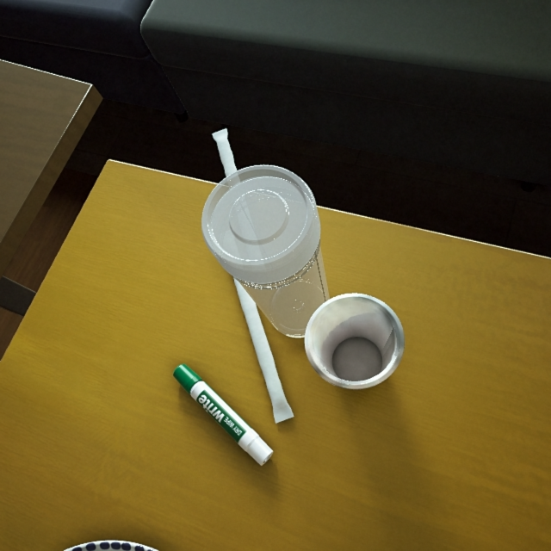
Input: If I'm looking through this camera, how far away is the clear container near x=268, y=256 in millimeters? Leave out the unit.
Output: 308
Input: Camera distance of pixel x=337, y=184 in millimeters? Leave out the unit.
Output: 1386
Input: quick q: pixel x=85, y=43 farther from cam than the green marker near x=261, y=455? Reply YES or NO.
Output: YES
Input: Need the camera-distance difference: pixel x=135, y=63 minus the wrapped straw near x=275, y=386. [millimeters] Leave out the unit.
Output: 823
Input: Okay, pixel x=184, y=52 versus pixel x=0, y=421: which one's closer to the camera?
Output: pixel x=0, y=421
Input: Depth estimate for pixel x=325, y=38, please. [millimeters] Leave out the unit.
Output: 1008
Input: Find the distance between pixel x=499, y=115 and the camera. [millimeters] Leave out the unit.
Output: 980
